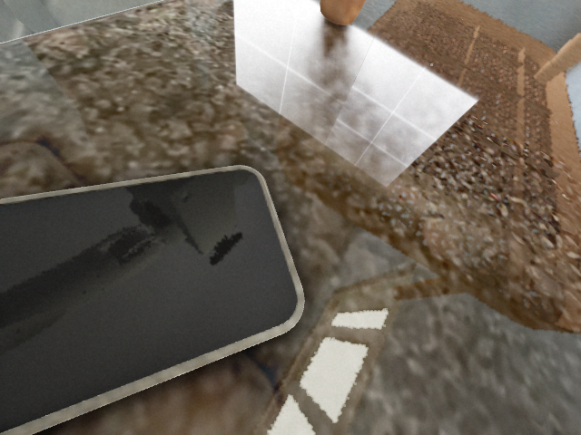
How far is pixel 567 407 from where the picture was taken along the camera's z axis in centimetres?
9.7

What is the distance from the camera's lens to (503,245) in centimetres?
13.1

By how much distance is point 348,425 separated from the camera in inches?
3.11

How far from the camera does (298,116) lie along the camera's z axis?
14.4cm

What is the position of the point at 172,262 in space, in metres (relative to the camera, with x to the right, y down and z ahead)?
(-0.044, 0.017, 0.081)

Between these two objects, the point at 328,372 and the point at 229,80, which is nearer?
the point at 328,372

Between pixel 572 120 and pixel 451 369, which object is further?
pixel 572 120

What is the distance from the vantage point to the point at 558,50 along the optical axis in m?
0.31

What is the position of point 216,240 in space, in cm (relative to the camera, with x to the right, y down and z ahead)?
(-3.0, 0.9, 8.8)

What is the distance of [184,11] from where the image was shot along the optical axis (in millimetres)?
170

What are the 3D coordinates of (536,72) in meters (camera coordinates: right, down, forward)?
(0.294, -0.174, 0.257)

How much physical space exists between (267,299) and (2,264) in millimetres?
89

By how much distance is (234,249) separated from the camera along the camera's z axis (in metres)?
0.09

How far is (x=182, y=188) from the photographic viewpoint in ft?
0.31

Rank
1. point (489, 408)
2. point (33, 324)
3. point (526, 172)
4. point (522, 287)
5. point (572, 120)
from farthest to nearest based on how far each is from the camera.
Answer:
point (572, 120) → point (526, 172) → point (522, 287) → point (489, 408) → point (33, 324)

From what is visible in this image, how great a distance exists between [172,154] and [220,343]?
94 millimetres

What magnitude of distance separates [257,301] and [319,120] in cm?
12.1

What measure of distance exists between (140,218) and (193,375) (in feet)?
0.20

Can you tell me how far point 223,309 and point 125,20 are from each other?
209 millimetres

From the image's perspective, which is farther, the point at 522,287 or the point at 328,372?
the point at 522,287

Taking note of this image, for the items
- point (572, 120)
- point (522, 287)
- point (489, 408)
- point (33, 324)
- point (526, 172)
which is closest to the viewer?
point (33, 324)

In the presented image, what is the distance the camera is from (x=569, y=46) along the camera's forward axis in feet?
1.06

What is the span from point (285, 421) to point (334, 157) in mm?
128
